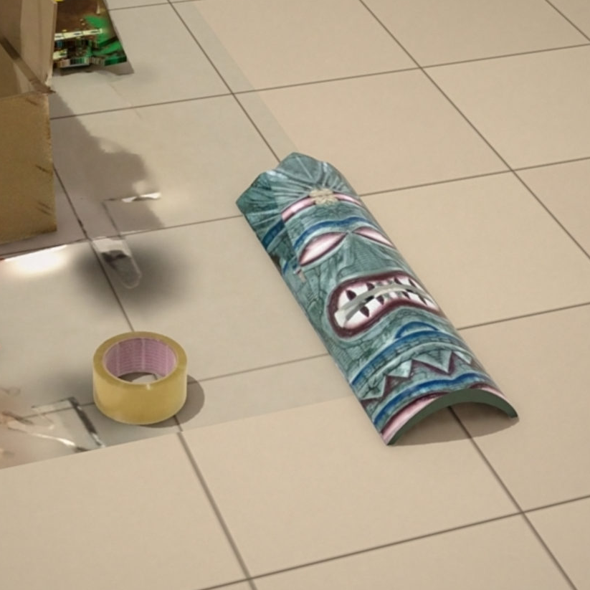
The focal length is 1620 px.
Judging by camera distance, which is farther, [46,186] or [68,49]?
[68,49]

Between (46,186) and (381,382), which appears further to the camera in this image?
(46,186)

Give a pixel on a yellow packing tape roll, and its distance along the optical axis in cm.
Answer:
(160,356), 181.6 cm

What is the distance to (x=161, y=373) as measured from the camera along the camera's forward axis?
1829 mm

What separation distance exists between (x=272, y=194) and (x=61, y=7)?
0.58 m

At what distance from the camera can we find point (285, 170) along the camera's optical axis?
2.09m

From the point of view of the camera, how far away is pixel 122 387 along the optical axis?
1.74 m

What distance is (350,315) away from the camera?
188.0 cm

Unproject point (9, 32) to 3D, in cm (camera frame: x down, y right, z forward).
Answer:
(-32.6, -35.4, 200.5)

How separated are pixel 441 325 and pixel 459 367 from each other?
8.9 centimetres

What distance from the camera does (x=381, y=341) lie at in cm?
183.2

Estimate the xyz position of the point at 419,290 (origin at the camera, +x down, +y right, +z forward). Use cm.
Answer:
(-0.5, 14.8, 191.9)

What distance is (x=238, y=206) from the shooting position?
2.12 metres

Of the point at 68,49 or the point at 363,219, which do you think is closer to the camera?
the point at 363,219

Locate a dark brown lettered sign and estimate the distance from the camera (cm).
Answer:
(82, 51), 237.6 cm

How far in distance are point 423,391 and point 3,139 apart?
0.59 m

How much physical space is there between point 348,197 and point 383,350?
0.999 ft

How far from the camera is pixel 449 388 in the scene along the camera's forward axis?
5.748 feet

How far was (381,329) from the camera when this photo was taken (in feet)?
6.05
